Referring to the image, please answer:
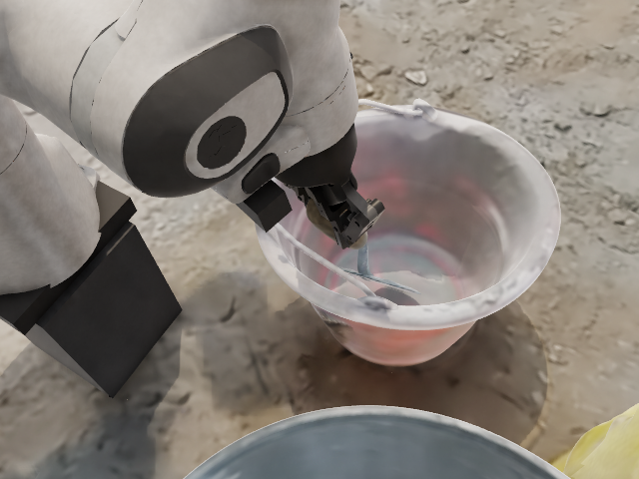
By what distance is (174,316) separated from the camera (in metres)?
0.852

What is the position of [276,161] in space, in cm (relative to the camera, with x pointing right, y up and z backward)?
(-2.9, 5.2, -43.9)

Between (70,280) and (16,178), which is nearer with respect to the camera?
(16,178)

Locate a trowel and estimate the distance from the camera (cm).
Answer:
(362, 246), 68.7 cm

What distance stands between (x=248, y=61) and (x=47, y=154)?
0.343 metres

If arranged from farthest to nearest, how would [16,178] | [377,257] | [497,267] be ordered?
[377,257]
[497,267]
[16,178]

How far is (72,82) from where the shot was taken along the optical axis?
34.2 cm

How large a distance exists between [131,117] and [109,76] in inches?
1.00

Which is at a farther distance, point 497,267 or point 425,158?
point 425,158

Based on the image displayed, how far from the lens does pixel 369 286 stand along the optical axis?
85.5cm

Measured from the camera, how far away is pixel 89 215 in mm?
659

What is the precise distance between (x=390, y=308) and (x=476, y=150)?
0.246m

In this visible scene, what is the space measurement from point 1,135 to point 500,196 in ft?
1.661

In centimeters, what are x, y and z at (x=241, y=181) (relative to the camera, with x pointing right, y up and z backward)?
(-5.1, 3.8, -43.2)

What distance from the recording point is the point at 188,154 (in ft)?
1.111

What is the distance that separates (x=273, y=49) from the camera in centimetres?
34.7

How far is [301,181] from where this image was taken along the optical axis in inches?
19.47

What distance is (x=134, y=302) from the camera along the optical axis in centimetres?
75.9
